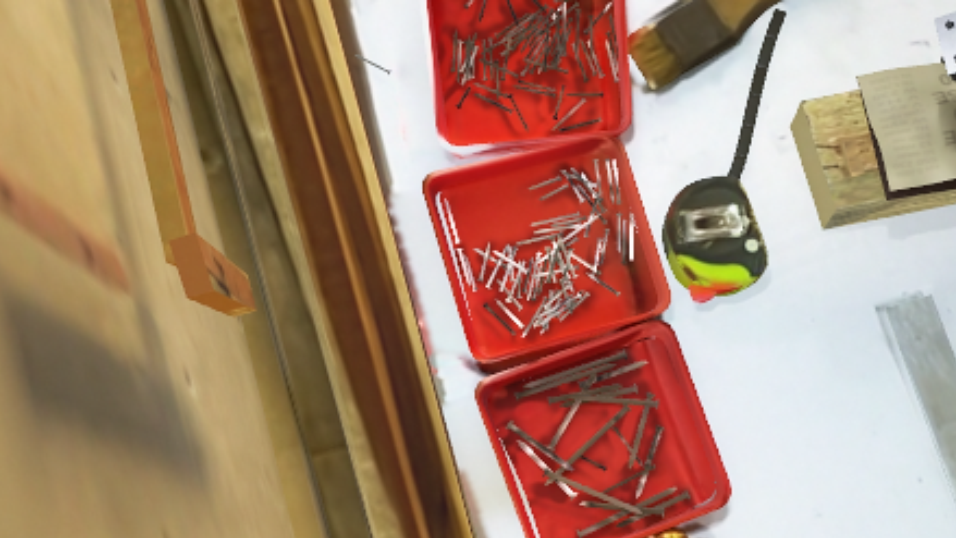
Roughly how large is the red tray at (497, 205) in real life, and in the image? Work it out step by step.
Actual span ≈ 11.8 cm
Edge pixels: (446, 271), (646, 214)
Span in the image = √((646 − 446)² + (271 − 214)²) = 208 px
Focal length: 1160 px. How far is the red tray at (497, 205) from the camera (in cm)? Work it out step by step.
Distance = focal length × actual span / span in the image = 1160 × 11.8 / 208 = 65.8 cm
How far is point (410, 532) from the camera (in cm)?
63.8
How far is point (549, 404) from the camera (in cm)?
65.4
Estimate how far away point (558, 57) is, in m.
0.682
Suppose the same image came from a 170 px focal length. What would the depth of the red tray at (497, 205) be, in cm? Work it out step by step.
Distance = focal length × actual span / span in the image = 170 × 11.8 / 208 = 9.6 cm
